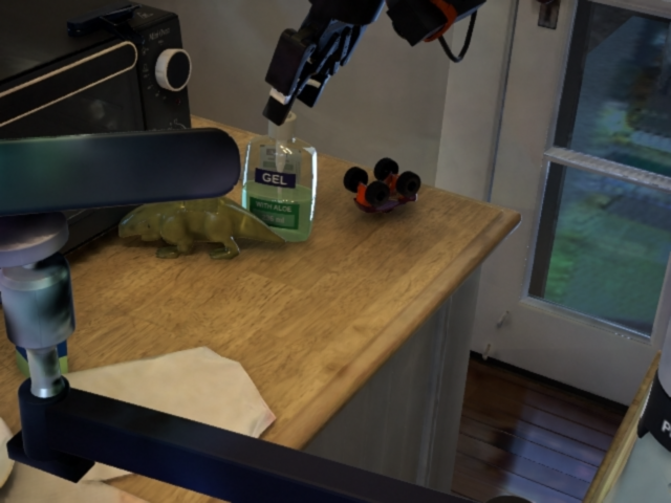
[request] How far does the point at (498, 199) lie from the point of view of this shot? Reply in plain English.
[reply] The point at (498, 199) appears at a camera distance of 250.1 centimeters.
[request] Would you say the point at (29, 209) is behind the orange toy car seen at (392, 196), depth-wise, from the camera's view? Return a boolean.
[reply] false
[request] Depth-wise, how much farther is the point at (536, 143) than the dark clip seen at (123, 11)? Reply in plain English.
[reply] The range offset of the point at (536, 143) beyond the dark clip seen at (123, 11) is 125.9 centimeters.
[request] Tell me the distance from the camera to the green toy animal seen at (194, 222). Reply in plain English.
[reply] The distance between the lens and the green toy animal seen at (194, 222) is 120.1 centimeters.
